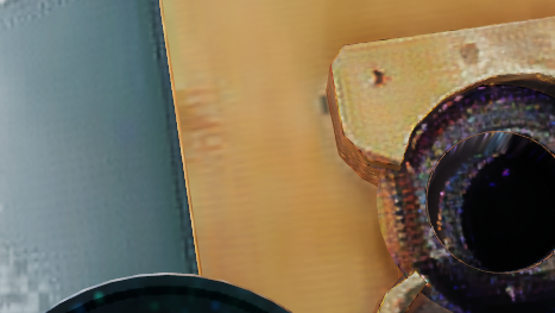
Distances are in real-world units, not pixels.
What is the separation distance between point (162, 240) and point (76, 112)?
35 millimetres

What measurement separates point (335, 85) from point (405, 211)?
2.7 centimetres

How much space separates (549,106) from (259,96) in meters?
0.056

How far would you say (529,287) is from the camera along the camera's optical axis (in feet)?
0.744

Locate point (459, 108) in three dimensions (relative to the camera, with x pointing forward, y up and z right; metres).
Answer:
(0.234, 0.009, 0.034)

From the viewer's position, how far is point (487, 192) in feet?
0.794

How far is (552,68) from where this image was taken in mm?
232

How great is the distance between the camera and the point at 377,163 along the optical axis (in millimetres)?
229

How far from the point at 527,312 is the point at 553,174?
1.11 inches

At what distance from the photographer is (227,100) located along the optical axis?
0.249 meters

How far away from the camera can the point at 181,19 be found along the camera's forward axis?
25.2cm

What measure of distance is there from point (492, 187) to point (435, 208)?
12mm

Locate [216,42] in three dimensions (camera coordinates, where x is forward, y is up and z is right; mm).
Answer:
(251, 24, -13)

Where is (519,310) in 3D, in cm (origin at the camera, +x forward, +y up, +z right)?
(22.6, -2.8, 4.4)

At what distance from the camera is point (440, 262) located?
0.228m

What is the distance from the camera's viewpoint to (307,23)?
252mm

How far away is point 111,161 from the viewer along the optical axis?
0.269 meters
